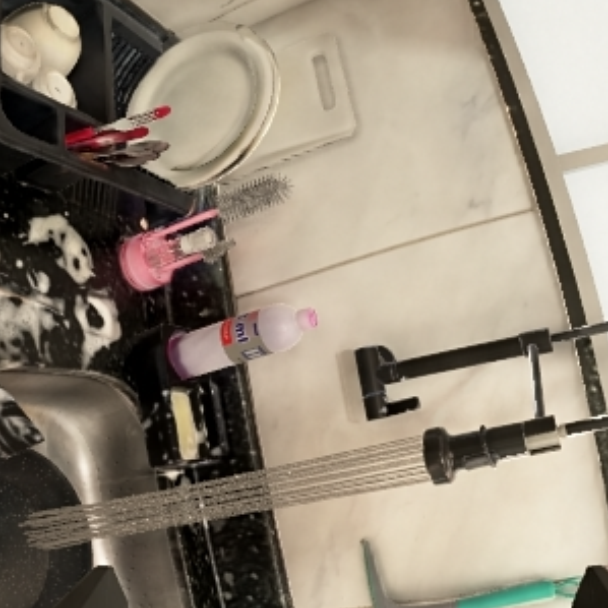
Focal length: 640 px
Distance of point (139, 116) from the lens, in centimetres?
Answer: around 81.7cm
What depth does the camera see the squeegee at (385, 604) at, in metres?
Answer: around 0.809m
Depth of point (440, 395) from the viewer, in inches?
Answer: around 33.5in
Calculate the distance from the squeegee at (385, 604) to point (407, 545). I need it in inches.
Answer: around 3.5in
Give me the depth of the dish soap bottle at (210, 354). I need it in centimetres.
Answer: around 88.3cm
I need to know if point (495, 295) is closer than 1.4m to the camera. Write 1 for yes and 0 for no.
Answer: 1
